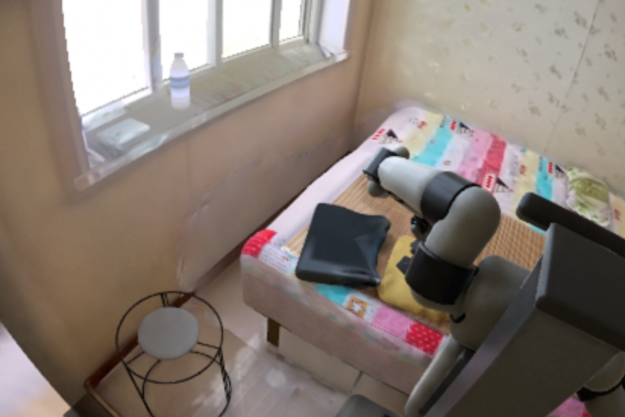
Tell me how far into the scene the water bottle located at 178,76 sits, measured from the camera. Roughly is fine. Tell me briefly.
Depth: 1.2 m.

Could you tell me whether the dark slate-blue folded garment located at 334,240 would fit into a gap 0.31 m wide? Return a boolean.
True

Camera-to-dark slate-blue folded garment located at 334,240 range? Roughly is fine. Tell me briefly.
About 1.2 m from the camera.

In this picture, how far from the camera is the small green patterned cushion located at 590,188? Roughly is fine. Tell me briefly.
Looks like 1.7 m.

